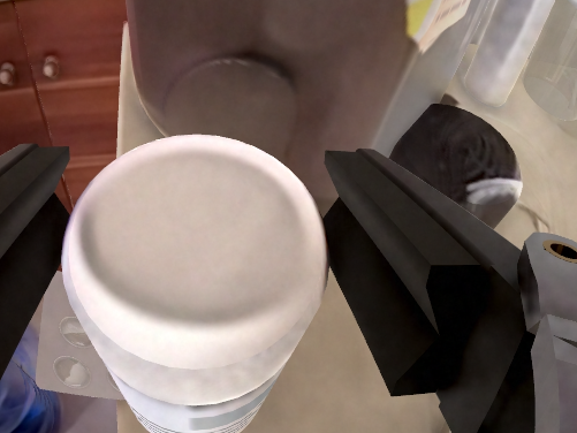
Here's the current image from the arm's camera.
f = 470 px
- What's the front-to-back distance from the spot at pixel (214, 192) to the spot at pixel (499, 136), relative to the camera?
- about 209 mm
- What is the Euclidean distance between the spot at pixel (251, 141) and the spot at pixel (214, 192)?
- about 144 mm
- Tell me the distance from the viewpoint to the spot at pixel (82, 223).
- about 87 mm
- Tell me how far into the scene the spot at pixel (262, 267) sits, measured from the camera.
- about 89 mm
- From where this photo was taken, how far away is the spot at pixel (251, 141)?
- about 236 mm
- What's the distance to the spot at pixel (144, 250) from the camera position?
- about 87 mm
- What distance is the spot at pixel (506, 25) from the camera at?
- about 339 mm
- dist the spot at pixel (499, 136) to the spot at pixel (506, 25)?
- about 110 mm
